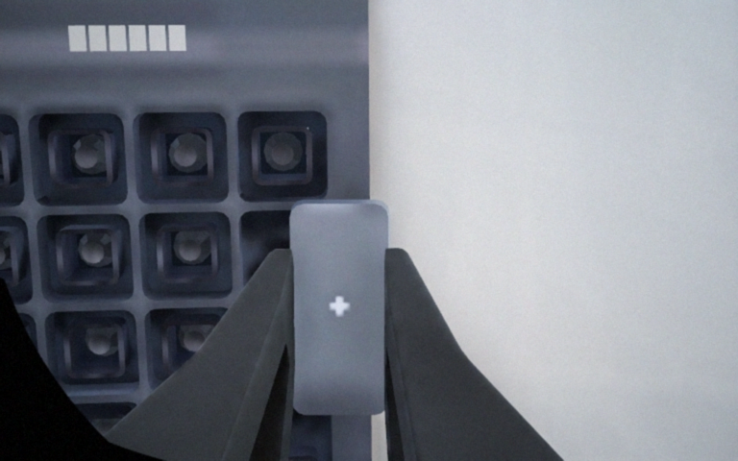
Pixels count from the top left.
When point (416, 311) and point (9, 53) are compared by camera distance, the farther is point (9, 53).
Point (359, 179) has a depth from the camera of sixteen centimetres.
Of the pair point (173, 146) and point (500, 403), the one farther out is point (173, 146).
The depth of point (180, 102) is fifteen centimetres.
